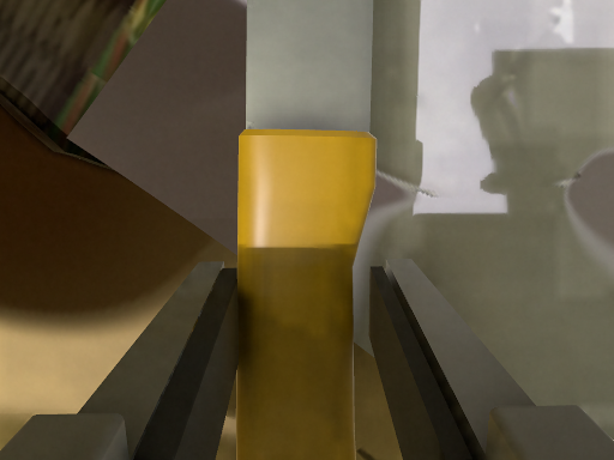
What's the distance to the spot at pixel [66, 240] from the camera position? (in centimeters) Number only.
11.4
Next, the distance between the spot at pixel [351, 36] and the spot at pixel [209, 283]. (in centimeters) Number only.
4.1
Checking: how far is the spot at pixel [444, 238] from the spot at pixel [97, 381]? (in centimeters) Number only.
8.7
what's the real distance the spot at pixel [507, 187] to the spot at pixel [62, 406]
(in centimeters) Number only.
11.5
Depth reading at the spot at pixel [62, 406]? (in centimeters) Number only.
11.9
